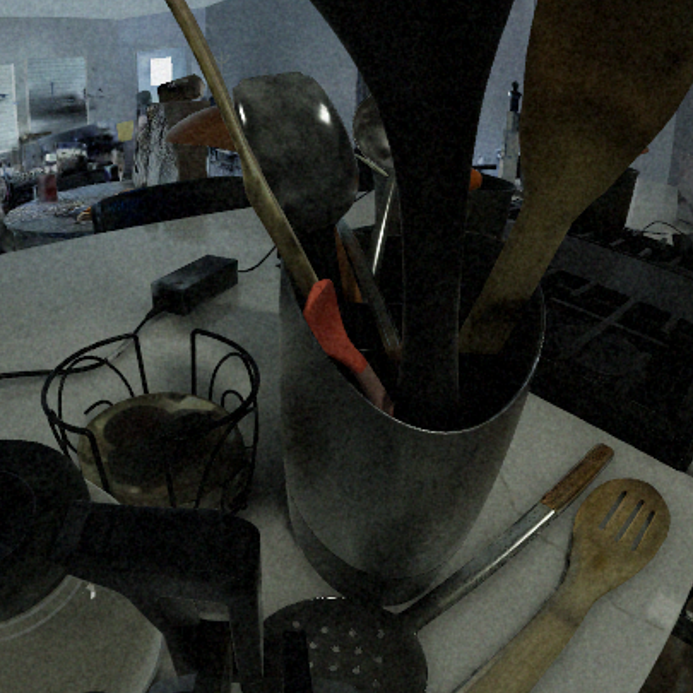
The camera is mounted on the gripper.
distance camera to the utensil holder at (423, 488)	16.1 centimeters
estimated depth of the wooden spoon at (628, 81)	11.7 centimeters
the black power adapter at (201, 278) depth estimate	51.9 centimeters
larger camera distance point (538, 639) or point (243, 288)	point (243, 288)
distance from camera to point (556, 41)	10.8 centimeters
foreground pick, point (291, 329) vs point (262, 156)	point (291, 329)
